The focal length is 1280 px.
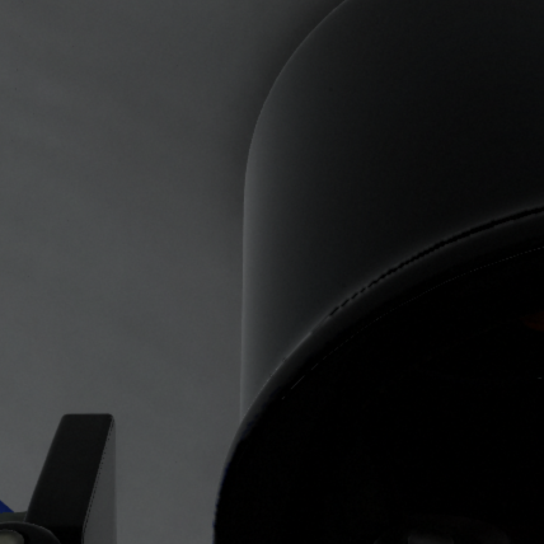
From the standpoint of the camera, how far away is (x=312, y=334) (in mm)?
146

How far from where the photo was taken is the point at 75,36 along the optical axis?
0.219m

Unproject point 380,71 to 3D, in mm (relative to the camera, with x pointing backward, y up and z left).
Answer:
(-184, 29, -15)

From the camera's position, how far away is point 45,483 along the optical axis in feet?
0.490

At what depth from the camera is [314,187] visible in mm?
177

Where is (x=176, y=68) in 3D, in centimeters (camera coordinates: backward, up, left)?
(-22.3, 3.6, 1.7)

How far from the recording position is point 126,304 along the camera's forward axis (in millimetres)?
255

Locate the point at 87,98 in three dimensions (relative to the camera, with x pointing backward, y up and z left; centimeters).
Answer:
(-22.7, 3.1, 3.3)

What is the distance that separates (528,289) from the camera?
5.39 inches

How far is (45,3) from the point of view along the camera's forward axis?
21.6cm

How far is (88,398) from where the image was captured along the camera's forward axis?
0.270 meters

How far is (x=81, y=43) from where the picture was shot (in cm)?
22.0
